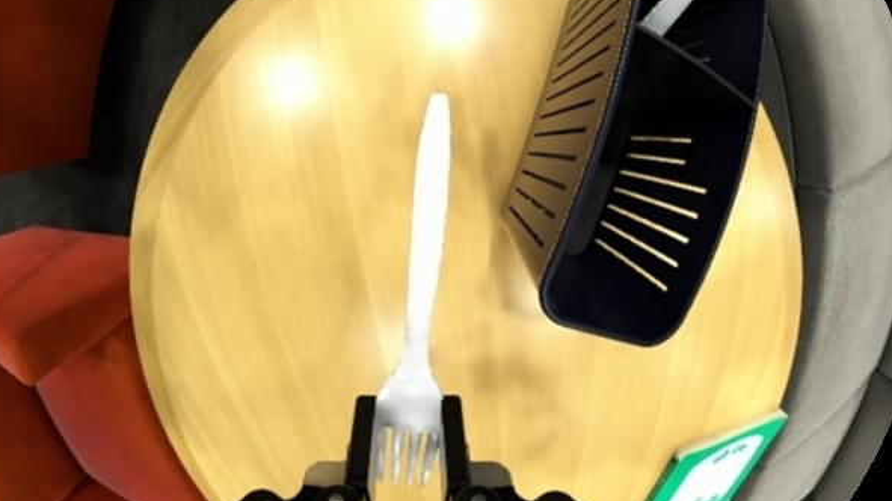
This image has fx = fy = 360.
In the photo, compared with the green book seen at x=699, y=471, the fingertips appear higher.
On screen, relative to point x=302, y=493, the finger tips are higher.
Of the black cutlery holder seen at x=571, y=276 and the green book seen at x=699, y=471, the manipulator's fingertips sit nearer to the black cutlery holder.
